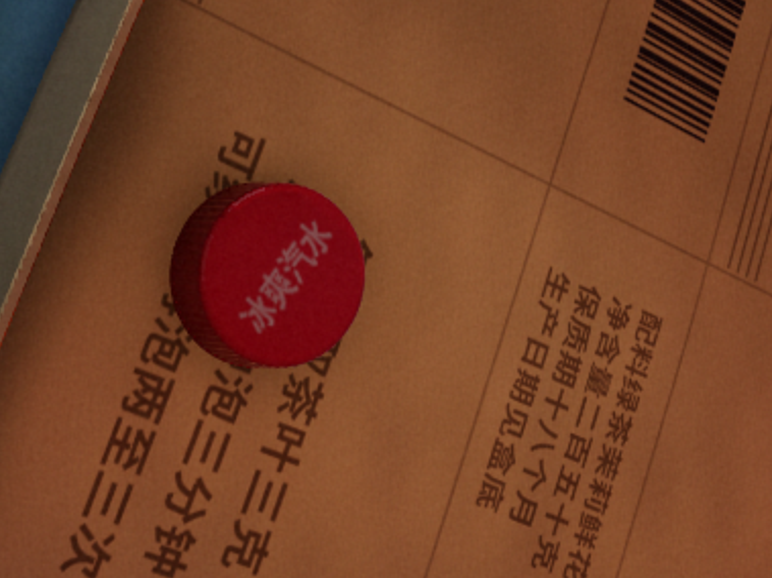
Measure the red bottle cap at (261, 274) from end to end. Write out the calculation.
Physical size ≈ 3.2 cm
Opposite edges: (169, 274), (364, 274)
Size in the image = 364 − 169 = 195 px
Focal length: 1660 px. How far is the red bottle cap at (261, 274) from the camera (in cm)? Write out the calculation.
Distance from the camera = focal length × physical size ÷ size in the image = 1660 × 3.2 ÷ 195 = 27.2 cm
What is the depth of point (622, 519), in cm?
31.2
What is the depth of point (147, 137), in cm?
27.3
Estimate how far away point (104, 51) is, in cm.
24.2
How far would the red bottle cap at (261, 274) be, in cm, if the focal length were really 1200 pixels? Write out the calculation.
Distance from the camera = focal length × physical size ÷ size in the image = 1200 × 3.2 ÷ 195 = 19.7 cm
